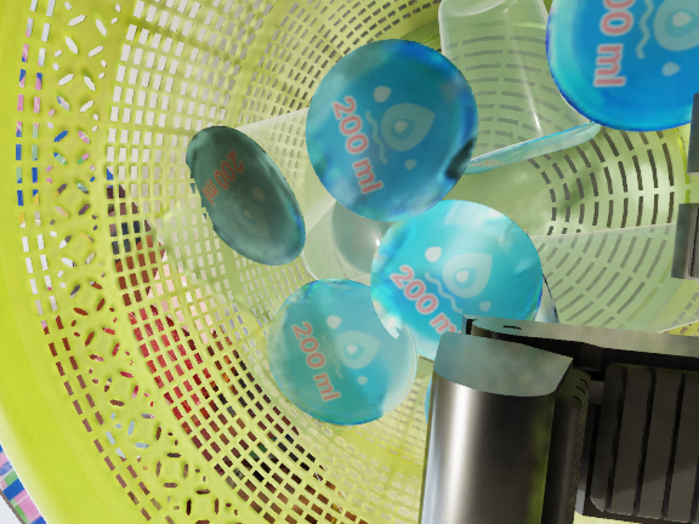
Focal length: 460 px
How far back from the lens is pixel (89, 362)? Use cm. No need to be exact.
19 cm
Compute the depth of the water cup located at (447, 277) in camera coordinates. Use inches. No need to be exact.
8 in
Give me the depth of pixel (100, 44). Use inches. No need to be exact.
7 in
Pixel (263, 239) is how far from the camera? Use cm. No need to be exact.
22 cm
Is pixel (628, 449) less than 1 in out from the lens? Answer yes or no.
no
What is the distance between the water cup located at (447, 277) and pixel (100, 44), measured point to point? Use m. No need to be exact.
0.16 m
